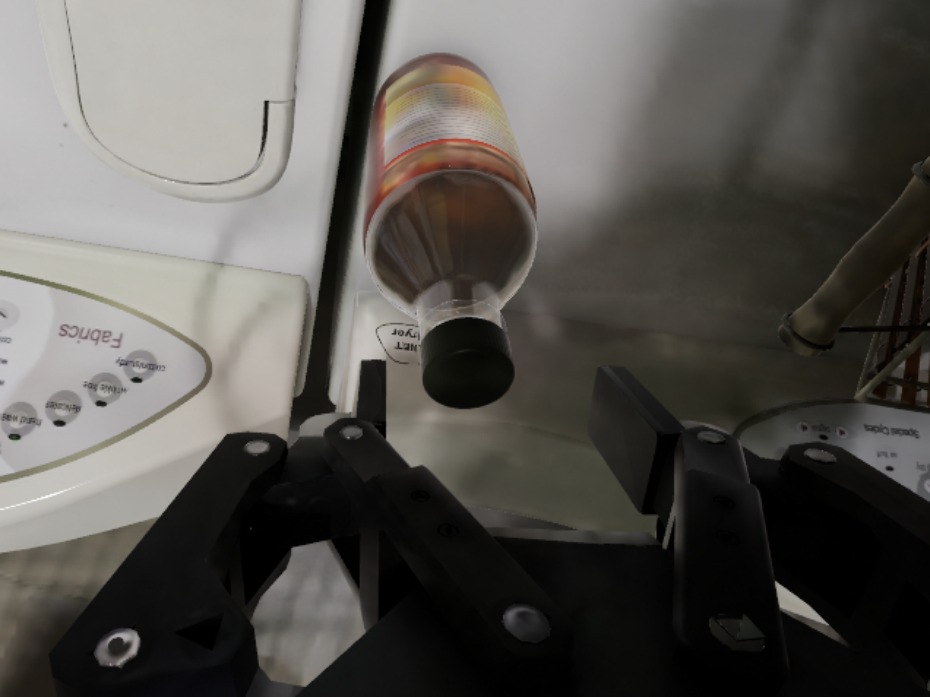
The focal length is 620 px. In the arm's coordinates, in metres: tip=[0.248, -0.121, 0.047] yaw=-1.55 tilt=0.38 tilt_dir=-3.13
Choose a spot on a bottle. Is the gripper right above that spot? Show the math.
Bottle: at (426, 252)
Where the gripper would land: (482, 362)
Offset right in the picture ~ -0.014 m
Offset up in the picture ~ 0.005 m
Picture right, in the arm's axes = (cos(yaw), sin(yaw)) = (cos(-1.55), sin(-1.55)) = (0.021, -1.000)
Picture up, in the arm's axes = (-sin(yaw), cos(yaw)) = (1.000, 0.021)
Move = offset right * picture right + offset up * picture up = -0.014 * (0.021, -1.000) + 0.005 * (1.000, 0.021) = (0.005, 0.014) m
Goal = tip + move = (0.248, -0.121) + (0.005, 0.014) = (0.253, -0.107) m
Length of the move = sqrt(0.005**2 + 0.014**2) = 0.015 m
Lined up (within 0.02 m)? 0.015 < 0.02, so yes
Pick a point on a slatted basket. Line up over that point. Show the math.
Slatted basket: at (863, 268)
Where the gripper would land: (482, 362)
Offset right in the picture ~ 0.170 m
Offset up in the picture ~ -0.022 m, after correcting for the viewing angle (in raw pixels, the point is above the landing spot)
Picture right, in the arm's axes = (cos(yaw), sin(yaw)) = (cos(-1.55), sin(-1.55)) = (0.021, -1.000)
Picture up, in the arm's axes = (-sin(yaw), cos(yaw)) = (1.000, 0.021)
Move = offset right * picture right + offset up * picture up = 0.170 * (0.021, -1.000) + (-0.022) * (1.000, 0.021) = (-0.018, -0.170) m
Goal = tip + move = (0.248, -0.121) + (-0.018, -0.170) = (0.230, -0.291) m
Length of the move = sqrt((-0.018)**2 + (-0.170)**2) = 0.171 m
Already lined up (within 0.02 m)? 0.171 >= 0.02, so no
